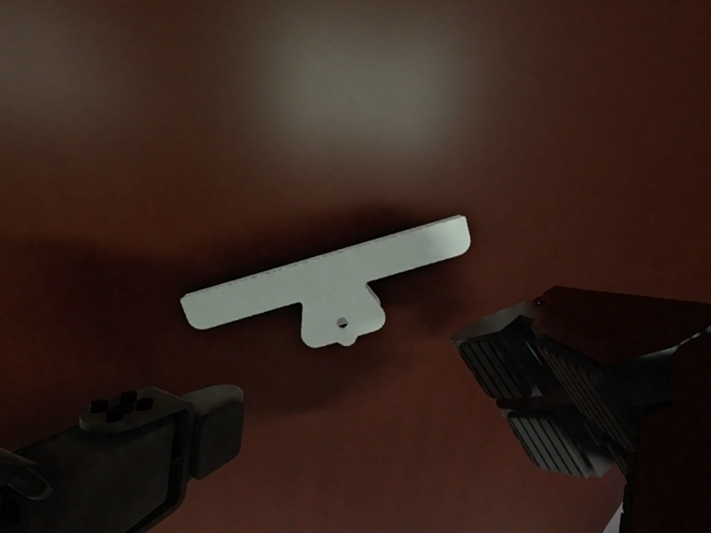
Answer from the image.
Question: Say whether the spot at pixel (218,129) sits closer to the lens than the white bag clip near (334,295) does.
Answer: yes

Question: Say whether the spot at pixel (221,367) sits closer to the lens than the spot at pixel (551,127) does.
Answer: no

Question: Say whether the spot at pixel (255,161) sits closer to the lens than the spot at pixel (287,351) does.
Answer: yes

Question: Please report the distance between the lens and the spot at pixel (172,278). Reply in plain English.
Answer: The spot at pixel (172,278) sits 162mm from the camera.

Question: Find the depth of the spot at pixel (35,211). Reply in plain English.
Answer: The depth of the spot at pixel (35,211) is 142mm.

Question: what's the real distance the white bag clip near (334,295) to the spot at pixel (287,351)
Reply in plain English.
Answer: The spot at pixel (287,351) lies at a distance from the white bag clip near (334,295) of about 53mm.

